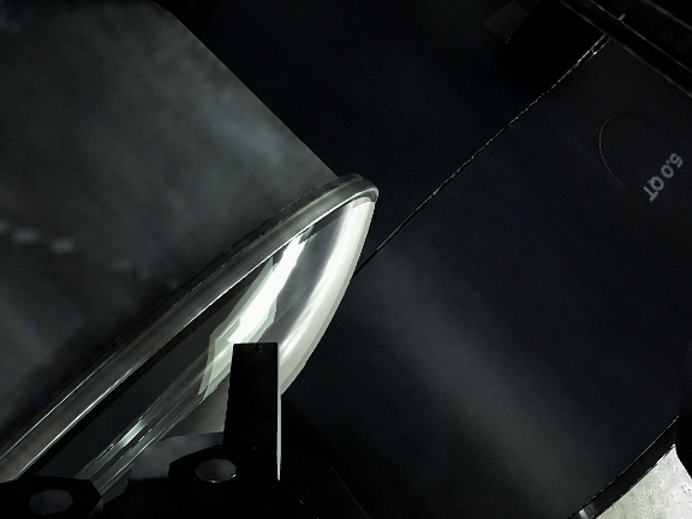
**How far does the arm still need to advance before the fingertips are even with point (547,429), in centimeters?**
19.3 cm along the approach axis.

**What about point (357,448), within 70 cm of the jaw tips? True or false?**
True

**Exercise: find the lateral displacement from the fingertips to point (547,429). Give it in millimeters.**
Estimate: 68 mm right.

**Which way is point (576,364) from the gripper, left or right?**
I'm going with right.

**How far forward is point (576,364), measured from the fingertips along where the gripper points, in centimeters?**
Roughly 19.8 cm ahead of the tips.

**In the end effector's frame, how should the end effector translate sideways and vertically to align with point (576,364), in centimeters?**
Go 7.8 cm right and 9.2 cm down.

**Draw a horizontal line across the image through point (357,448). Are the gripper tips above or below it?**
The gripper tips appear above point (357,448) in the image.

